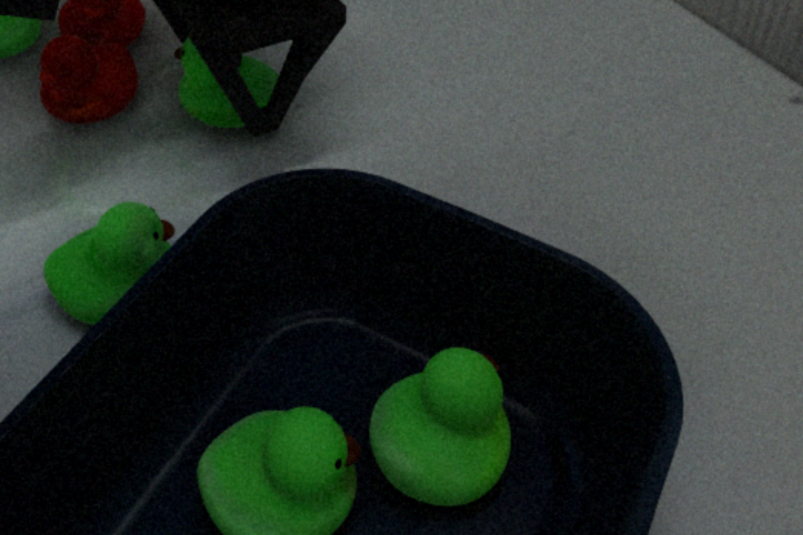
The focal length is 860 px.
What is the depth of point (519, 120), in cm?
44.3
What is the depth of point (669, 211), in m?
0.397
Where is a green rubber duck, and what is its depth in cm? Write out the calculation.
Position in the image: (299, 448)
Edge pixels: (197, 473), (354, 473)
Size in the image = 354 − 197 = 157 px
Physical size ≈ 5.2 cm
Depth = focal length × physical size ÷ size in the image = 860 × 5.2 ÷ 157 = 28.5 cm
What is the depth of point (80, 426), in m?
0.268
